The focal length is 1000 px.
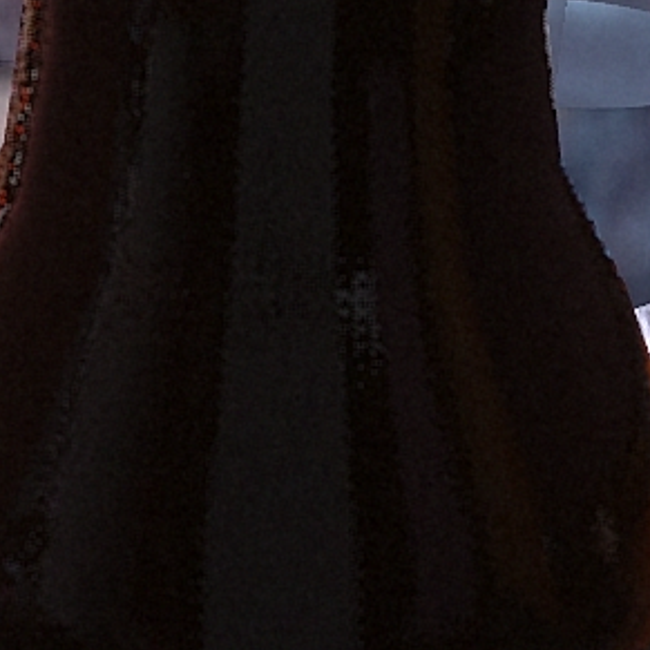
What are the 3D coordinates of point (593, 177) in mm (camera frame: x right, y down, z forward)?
(44, -24, 165)

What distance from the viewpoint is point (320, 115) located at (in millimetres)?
37

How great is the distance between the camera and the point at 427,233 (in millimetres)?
40

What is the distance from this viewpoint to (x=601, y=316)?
48 millimetres

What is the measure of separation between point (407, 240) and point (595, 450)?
1.4cm

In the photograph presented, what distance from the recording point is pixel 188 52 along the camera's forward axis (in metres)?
0.04

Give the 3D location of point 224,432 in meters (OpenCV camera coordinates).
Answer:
(-0.004, 0.004, 0.040)

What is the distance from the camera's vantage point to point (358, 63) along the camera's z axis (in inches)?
1.43

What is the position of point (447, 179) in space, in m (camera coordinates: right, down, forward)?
(0.005, -0.006, 0.040)

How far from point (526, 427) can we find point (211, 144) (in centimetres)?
1.8

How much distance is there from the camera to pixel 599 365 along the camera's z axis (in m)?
0.05

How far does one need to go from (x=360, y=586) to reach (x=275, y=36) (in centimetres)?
2.2

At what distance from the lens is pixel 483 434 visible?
42 mm

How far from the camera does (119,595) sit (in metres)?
0.04

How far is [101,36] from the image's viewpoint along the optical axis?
37mm

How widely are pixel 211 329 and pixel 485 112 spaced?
14mm
